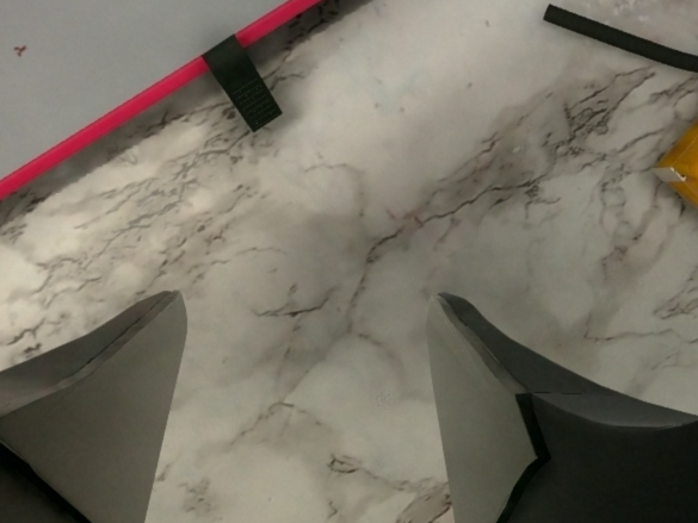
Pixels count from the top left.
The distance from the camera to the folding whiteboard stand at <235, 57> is 17 cm.
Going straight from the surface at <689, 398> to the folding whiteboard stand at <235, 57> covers 23 cm.
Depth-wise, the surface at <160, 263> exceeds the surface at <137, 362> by 10 cm.
